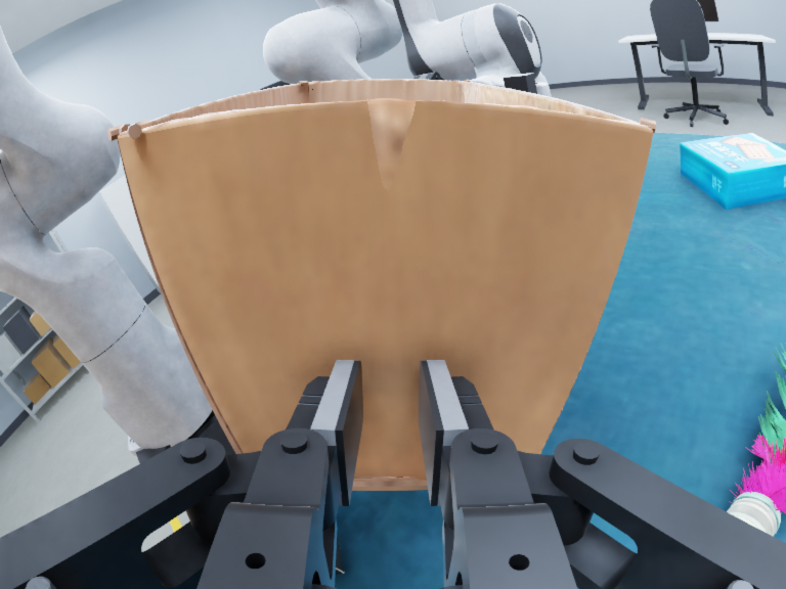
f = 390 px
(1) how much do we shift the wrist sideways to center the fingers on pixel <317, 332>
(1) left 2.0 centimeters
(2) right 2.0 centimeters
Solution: 1
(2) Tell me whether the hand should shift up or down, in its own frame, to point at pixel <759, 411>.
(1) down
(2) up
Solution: 1
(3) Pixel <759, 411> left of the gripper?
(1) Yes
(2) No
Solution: 2
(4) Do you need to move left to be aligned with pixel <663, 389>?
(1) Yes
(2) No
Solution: 2
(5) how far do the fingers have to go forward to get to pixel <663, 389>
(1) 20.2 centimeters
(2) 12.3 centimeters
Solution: 2
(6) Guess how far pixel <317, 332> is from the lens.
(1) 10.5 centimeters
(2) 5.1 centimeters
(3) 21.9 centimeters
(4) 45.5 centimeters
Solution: 1
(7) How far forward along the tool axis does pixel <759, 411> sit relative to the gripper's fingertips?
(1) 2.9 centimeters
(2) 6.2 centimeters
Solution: 2
